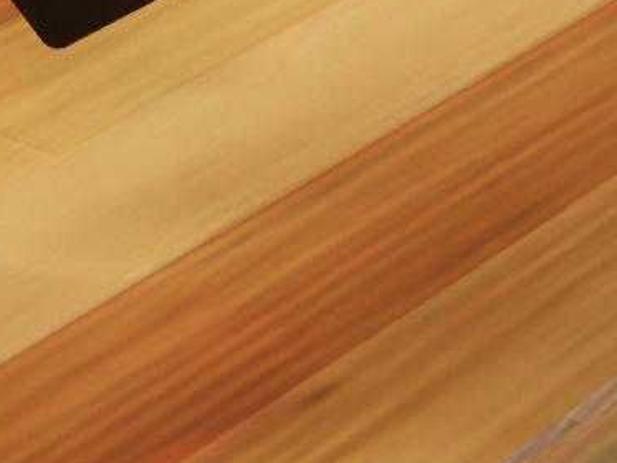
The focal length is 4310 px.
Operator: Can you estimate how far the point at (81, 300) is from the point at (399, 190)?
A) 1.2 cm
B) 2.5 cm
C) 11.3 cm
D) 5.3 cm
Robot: D)
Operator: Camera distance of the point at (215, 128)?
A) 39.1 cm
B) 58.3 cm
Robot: B)
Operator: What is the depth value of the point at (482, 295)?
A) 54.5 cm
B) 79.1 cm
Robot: A)
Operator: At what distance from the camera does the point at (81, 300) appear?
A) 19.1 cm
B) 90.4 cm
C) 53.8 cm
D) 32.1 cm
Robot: C)
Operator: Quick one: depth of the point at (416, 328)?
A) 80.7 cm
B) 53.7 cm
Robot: B)
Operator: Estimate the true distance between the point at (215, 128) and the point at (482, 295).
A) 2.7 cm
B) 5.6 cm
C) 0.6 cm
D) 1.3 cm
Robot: B)
